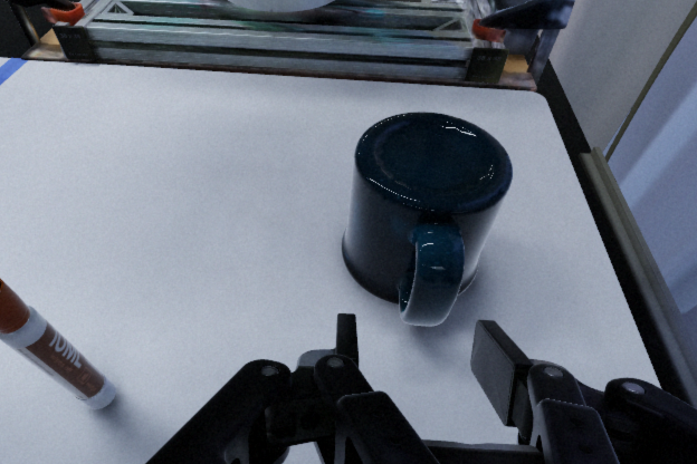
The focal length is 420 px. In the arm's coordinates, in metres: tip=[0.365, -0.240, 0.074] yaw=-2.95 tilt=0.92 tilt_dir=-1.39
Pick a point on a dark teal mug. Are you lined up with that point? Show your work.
Dark teal mug: pixel (446, 200)
Going straight down, the gripper lands at: (382, 415)
Gap right in the picture ≈ 0.026 m
Gap up in the picture ≈ 0.088 m
Picture right, in the arm's axes = (cos(yaw), sin(yaw)) = (cos(-2.95), sin(-2.95)) = (-0.982, -0.190)
Picture up, in the arm's axes = (-sin(yaw), cos(yaw)) = (0.190, -0.982)
Move = gap right · picture right + gap up · picture up = 0.026 · (-0.982, -0.190) + 0.088 · (0.190, -0.982) = (-0.009, -0.091) m
Target = tip + move = (0.365, -0.240) + (-0.009, -0.091) = (0.356, -0.331) m
Distance to move = √((-0.009)² + (-0.091)²) = 0.091 m
Lined up (within 0.02 m)? 0.091 ≥ 0.02, so no
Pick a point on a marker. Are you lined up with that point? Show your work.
Marker: pixel (77, 369)
Going straight down, the gripper lands at: (382, 415)
Gap right in the picture ≈ -0.162 m
Gap up in the picture ≈ 0.001 m
Picture right, in the arm's axes = (cos(yaw), sin(yaw)) = (cos(-2.95), sin(-2.95)) = (-0.982, -0.190)
Picture up, in the arm's axes = (-sin(yaw), cos(yaw)) = (0.190, -0.982)
Move = gap right · picture right + gap up · picture up = -0.162 · (-0.982, -0.190) + 0.001 · (0.190, -0.982) = (0.159, 0.030) m
Target = tip + move = (0.365, -0.240) + (0.159, 0.030) = (0.524, -0.210) m
Distance to move = √(0.159² + 0.030²) = 0.162 m
Lined up (within 0.02 m)? 0.162 ≥ 0.02, so no
